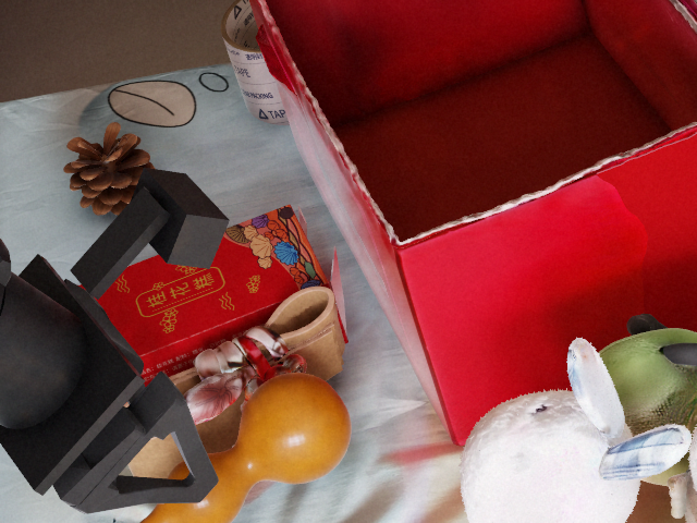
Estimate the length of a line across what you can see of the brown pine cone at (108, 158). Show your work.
Real size: about 4.4 cm
Opposite edges: (82, 193), (128, 132)
Apparent size = sqrt((128 - 82)^2 + (193 - 132)^2) = 76 px
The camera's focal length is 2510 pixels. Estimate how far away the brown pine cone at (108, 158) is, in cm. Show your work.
Distance = focal length * real size / apparent size = 2510 * 4.4 / 76 = 145.3 cm
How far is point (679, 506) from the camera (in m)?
1.020
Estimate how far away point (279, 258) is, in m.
1.260
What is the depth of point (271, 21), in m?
1.274
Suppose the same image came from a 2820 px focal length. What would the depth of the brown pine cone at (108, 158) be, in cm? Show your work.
Distance = focal length * real size / apparent size = 2820 * 4.4 / 76 = 163.3 cm
